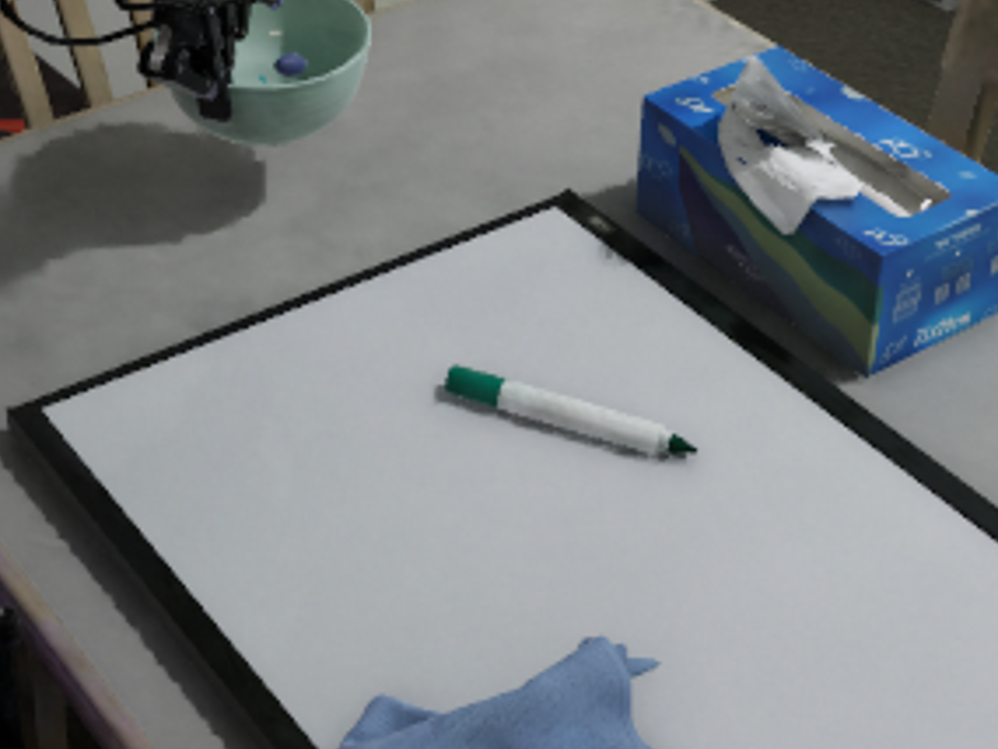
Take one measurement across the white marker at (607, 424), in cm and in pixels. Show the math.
Actual size ~ 11.9 cm
Opposite edges: (501, 393), (696, 450)
Apparent size = sqrt((696 - 501)**2 + (450 - 393)**2) = 203 px
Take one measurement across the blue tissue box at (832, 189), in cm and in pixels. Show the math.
Actual size ~ 15.2 cm
Opposite edges: (765, 303), (880, 108)
Apparent size = sqrt((880 - 765)**2 + (303 - 108)**2) = 226 px
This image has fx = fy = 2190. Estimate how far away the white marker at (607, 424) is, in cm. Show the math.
Depth = focal length * actual size / apparent size = 2190 * 11.9 / 203 = 128.4 cm
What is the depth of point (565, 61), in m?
1.694
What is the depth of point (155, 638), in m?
1.198
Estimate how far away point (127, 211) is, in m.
1.550
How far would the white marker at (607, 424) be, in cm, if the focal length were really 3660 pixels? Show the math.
Depth = focal length * actual size / apparent size = 3660 * 11.9 / 203 = 214.6 cm
